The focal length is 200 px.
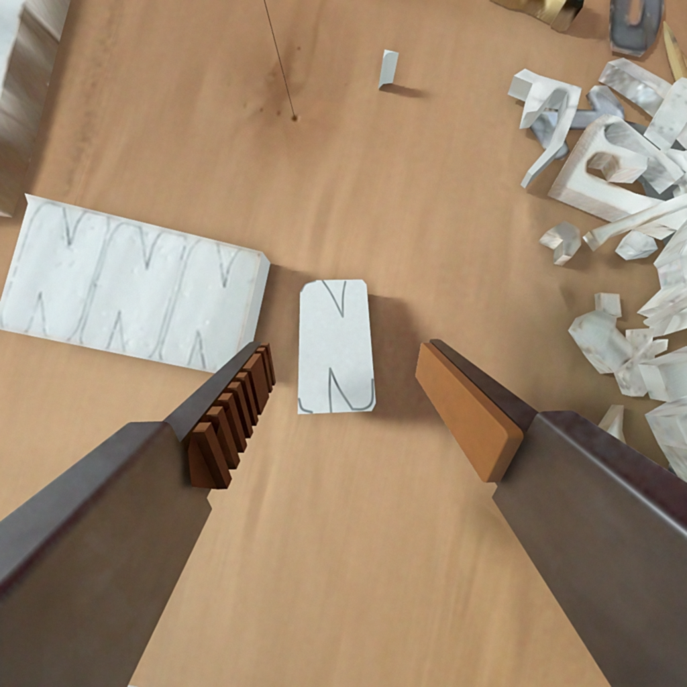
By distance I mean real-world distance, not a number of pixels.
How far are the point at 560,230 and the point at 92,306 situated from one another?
0.793 feet

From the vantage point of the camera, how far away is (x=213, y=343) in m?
0.096

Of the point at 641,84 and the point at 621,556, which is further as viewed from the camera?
the point at 641,84

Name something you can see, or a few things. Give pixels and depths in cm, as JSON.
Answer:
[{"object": "hooked foam offcut", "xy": [542, 96], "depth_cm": 11.1}, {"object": "white foam block", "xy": [207, 306], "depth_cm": 9.7}]

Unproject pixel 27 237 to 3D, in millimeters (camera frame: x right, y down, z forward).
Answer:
(-151, -50, 95)

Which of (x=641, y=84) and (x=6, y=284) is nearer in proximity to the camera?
(x=6, y=284)

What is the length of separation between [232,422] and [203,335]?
0.234 feet

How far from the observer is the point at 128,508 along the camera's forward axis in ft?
0.079

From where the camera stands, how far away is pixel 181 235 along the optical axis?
0.322 feet

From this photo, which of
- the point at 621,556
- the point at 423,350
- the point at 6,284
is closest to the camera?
the point at 621,556

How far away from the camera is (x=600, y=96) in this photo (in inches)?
4.83

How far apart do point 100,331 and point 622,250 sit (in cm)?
28.1

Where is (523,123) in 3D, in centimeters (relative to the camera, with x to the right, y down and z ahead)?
(10.5, -12.8, 11.6)

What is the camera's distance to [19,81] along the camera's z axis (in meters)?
0.103

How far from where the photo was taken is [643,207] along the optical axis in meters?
0.108

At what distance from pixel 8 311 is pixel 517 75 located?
286 millimetres

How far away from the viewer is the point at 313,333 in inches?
3.63

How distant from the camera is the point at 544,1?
4.75 inches
